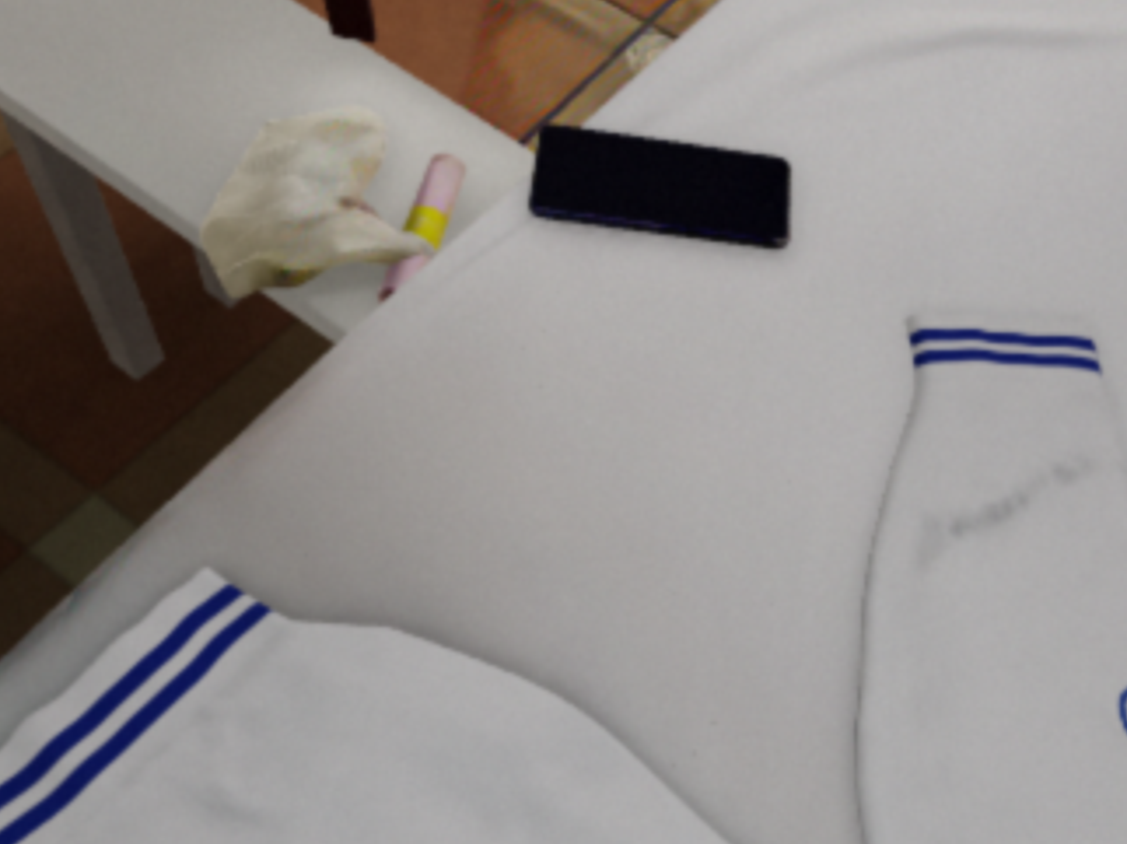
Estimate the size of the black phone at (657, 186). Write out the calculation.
Actual size ≈ 15.8 cm
Endpoints: (532, 168), (790, 205)
Size in the image = √((790 − 532)² + (205 − 168)²) = 261 px
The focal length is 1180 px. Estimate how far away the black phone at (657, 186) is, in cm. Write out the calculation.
Distance from the camera = focal length × actual size / size in the image = 1180 × 15.8 / 261 = 71.4 cm
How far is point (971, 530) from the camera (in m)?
0.616
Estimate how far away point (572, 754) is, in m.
0.524
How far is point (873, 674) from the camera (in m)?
0.571
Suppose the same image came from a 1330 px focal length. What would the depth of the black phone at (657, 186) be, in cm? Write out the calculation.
Distance from the camera = focal length × actual size / size in the image = 1330 × 15.8 / 261 = 80.5 cm
